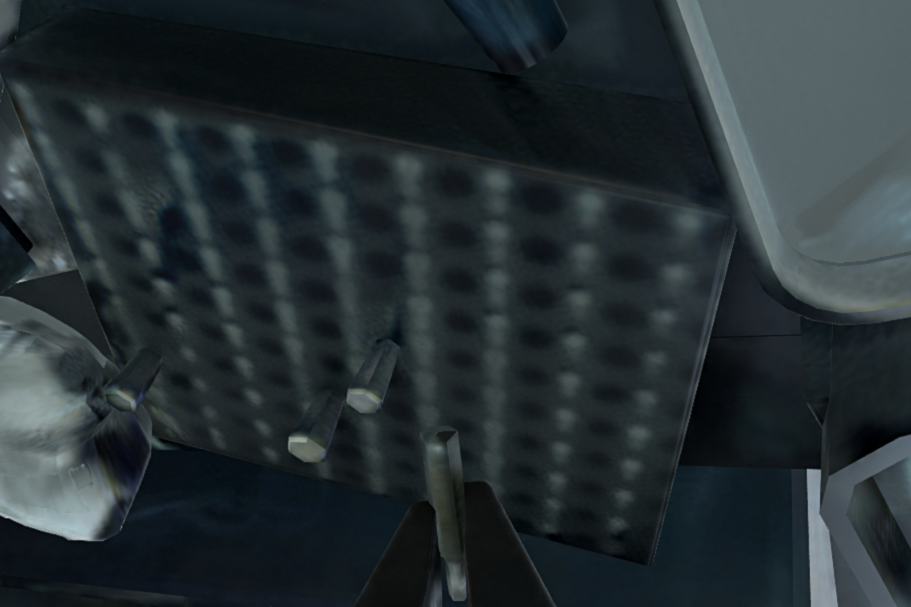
What distance is the black bit holder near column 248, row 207 from the robot's fingertips? Use inches.
Answer: 2.0 inches
